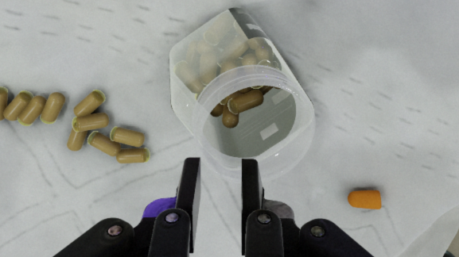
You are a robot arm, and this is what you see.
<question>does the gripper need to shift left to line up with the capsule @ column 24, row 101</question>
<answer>yes</answer>
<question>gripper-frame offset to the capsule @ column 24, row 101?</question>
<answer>It's 6.1 inches left, 0.5 inches down and 4.7 inches forward in the gripper's frame.</answer>
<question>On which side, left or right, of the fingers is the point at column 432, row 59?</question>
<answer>Right for the point at column 432, row 59.</answer>
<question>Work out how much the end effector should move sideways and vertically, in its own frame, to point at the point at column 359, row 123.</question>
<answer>Aligning the claw with the point at column 359, row 123 in gripper coordinates takes 4.3 inches right and 1.4 inches down.</answer>
